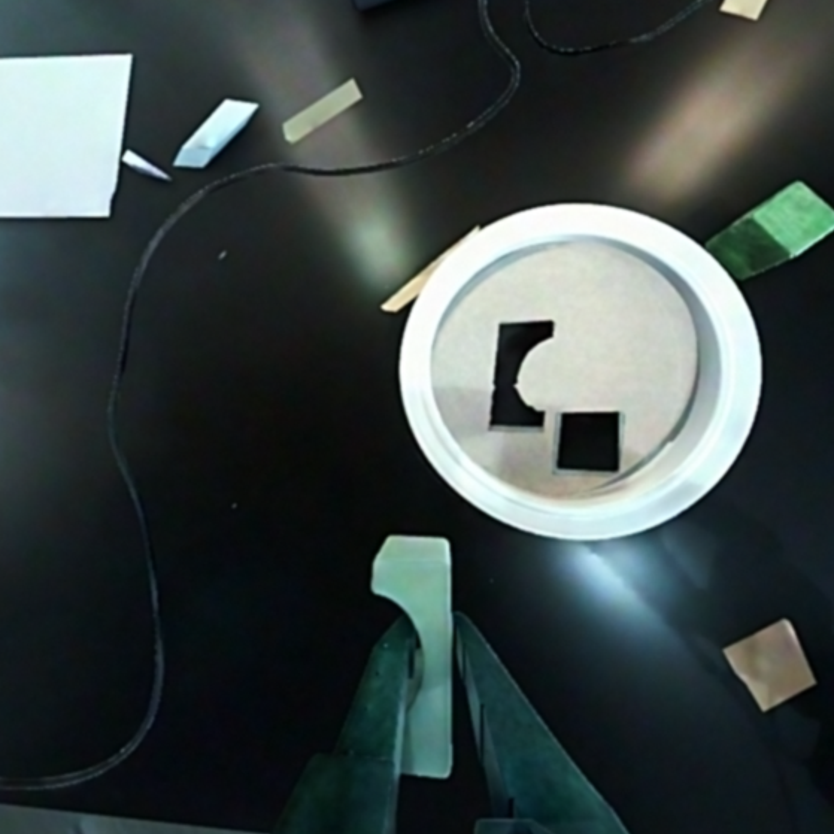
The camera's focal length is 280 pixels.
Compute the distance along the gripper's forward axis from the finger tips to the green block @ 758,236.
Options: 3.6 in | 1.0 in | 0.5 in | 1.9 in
1.0 in

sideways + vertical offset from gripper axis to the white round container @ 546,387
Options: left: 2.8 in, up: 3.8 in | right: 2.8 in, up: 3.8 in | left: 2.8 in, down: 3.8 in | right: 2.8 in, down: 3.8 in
right: 2.8 in, up: 3.8 in

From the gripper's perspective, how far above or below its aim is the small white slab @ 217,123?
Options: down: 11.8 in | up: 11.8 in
up: 11.8 in

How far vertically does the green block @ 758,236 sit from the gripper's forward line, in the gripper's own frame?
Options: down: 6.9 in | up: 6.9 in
up: 6.9 in

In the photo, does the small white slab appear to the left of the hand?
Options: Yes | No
Yes

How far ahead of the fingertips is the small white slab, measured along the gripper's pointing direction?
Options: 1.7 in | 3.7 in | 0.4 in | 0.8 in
3.7 in

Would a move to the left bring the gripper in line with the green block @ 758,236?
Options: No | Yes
No

